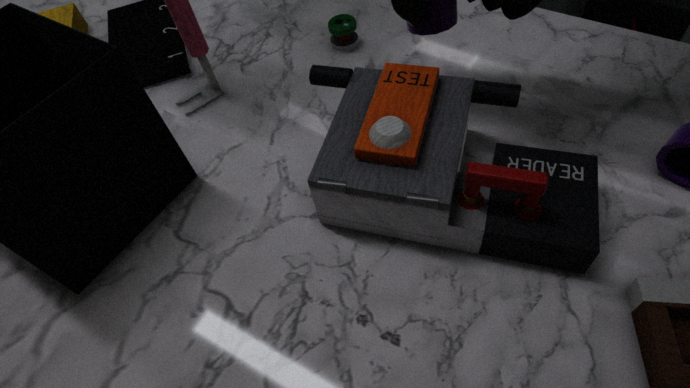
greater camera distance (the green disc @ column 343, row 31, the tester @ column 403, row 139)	The green disc
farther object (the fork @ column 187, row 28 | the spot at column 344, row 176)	The fork @ column 187, row 28
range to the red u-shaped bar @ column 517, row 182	295 mm
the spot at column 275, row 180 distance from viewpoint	411 mm
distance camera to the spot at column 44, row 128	290 mm
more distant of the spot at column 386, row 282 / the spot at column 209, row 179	The spot at column 209, row 179
